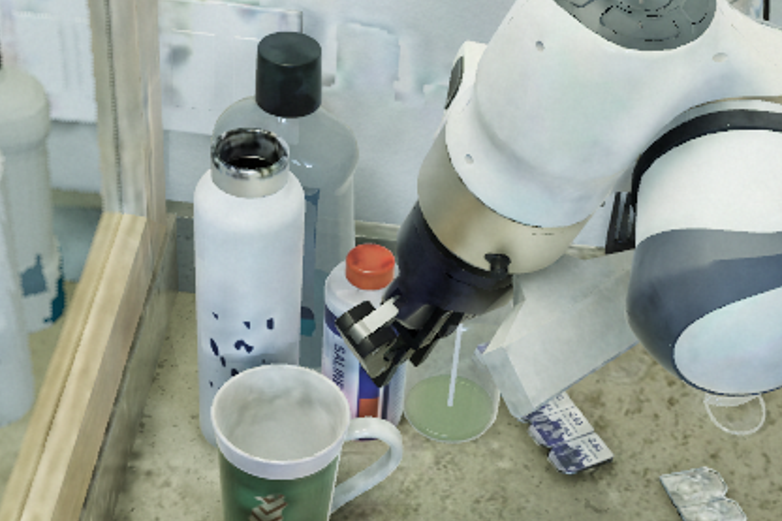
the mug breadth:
0.115 m.
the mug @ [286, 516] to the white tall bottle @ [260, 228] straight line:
0.192 m.
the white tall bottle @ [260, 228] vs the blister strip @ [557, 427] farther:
The blister strip.
